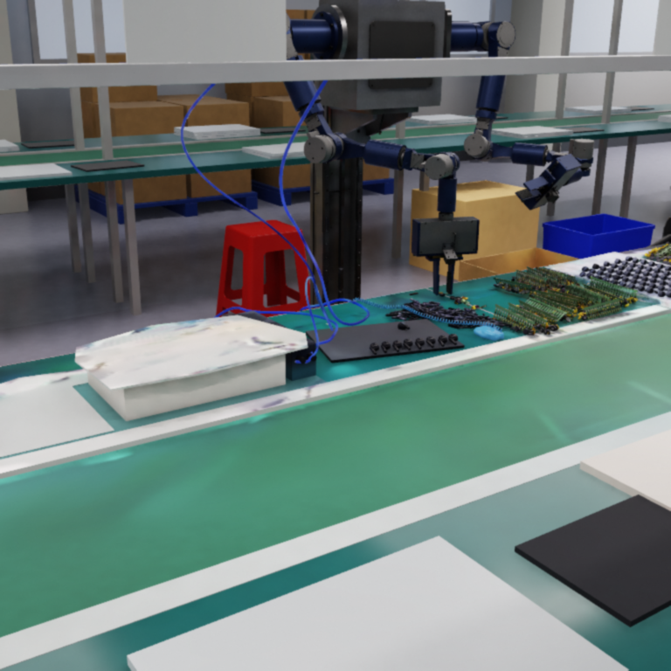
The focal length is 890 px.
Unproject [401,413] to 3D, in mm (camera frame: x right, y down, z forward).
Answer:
(115, 136, 1549)

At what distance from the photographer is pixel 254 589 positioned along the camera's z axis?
3.451 feet

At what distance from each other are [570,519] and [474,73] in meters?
0.657

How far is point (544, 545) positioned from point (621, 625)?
0.515 ft

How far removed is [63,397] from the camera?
5.175 feet

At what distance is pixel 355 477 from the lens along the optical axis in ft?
4.364

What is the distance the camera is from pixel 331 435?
1.465m

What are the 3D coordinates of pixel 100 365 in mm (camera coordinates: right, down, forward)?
(-404, 52, 1532)

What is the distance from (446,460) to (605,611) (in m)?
0.410

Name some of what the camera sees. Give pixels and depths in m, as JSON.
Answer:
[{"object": "circuit strip", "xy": [507, 324], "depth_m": 1.960}, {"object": "white sheet", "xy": [204, 353], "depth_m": 1.592}]

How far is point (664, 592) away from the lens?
104.0cm

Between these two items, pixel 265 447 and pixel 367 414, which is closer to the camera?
pixel 265 447

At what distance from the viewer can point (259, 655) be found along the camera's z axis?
0.924 metres

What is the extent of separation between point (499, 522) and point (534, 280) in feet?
3.947

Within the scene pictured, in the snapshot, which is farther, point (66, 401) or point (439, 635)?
point (66, 401)

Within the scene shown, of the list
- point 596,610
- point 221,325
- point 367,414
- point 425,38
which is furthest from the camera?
point 425,38

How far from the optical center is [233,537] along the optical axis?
1.171m

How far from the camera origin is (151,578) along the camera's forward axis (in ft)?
3.553
